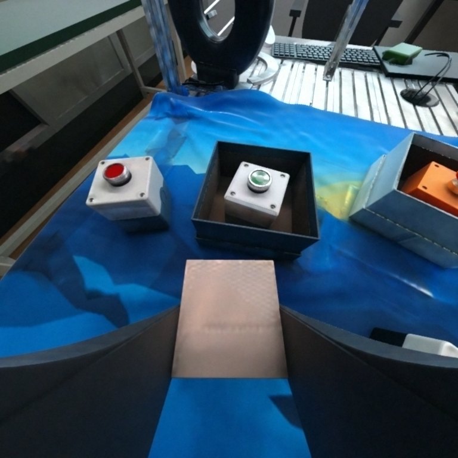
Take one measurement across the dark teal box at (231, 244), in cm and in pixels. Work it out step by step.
True size: about 15.0 cm
Endpoints: (194, 237), (298, 257)
Apparent size = sqrt((298 - 194)^2 + (257 - 237)^2) = 106 px
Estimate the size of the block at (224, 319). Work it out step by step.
True size: about 5.8 cm
Endpoints: (178, 319), (280, 319)
Apparent size = 280 - 178 = 102 px
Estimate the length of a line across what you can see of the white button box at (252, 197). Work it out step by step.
True size: about 6.8 cm
Endpoints: (227, 190), (280, 205)
Apparent size = sqrt((280 - 227)^2 + (205 - 190)^2) = 55 px
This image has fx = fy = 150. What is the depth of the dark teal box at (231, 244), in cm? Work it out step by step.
Distance from the camera = focal length * true size / apparent size = 150 * 15.0 / 106 = 21.2 cm
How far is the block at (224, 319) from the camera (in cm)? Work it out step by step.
Distance from the camera = focal length * true size / apparent size = 150 * 5.8 / 102 = 8.5 cm
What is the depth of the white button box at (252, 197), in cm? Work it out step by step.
Distance from the camera = focal length * true size / apparent size = 150 * 6.8 / 55 = 18.5 cm
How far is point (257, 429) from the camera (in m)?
0.154
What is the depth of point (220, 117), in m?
0.369
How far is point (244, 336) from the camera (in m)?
0.080
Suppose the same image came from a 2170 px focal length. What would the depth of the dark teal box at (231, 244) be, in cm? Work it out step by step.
Distance from the camera = focal length * true size / apparent size = 2170 * 15.0 / 106 = 307.1 cm
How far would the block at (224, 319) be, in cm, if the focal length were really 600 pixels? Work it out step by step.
Distance from the camera = focal length * true size / apparent size = 600 * 5.8 / 102 = 34.1 cm
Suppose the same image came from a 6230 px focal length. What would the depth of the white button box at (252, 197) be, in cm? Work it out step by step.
Distance from the camera = focal length * true size / apparent size = 6230 * 6.8 / 55 = 770.3 cm
